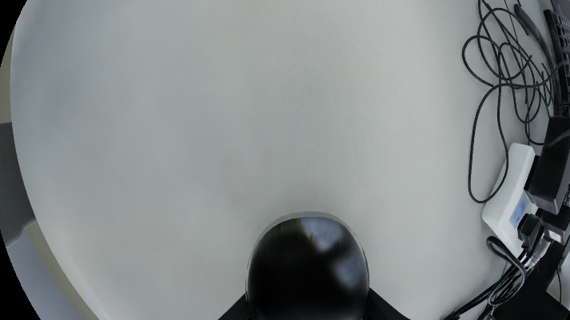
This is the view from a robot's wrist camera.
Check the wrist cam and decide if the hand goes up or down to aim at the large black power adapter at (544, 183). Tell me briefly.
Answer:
Looks like up.
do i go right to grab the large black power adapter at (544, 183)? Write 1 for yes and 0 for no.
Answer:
1
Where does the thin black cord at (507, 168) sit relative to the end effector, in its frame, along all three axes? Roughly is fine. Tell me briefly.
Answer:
18 cm to the right, 5 cm up and 5 cm forward, relative to the hand.
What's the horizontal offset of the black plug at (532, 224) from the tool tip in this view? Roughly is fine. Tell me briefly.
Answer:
It's 23 cm to the right.
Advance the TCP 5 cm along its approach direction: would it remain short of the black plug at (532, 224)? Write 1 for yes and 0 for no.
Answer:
0
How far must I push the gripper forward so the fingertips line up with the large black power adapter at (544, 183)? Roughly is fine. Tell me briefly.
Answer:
About 2 cm along the axis.
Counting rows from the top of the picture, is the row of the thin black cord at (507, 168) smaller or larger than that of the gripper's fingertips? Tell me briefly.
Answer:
The row number is smaller for the thin black cord at (507, 168).
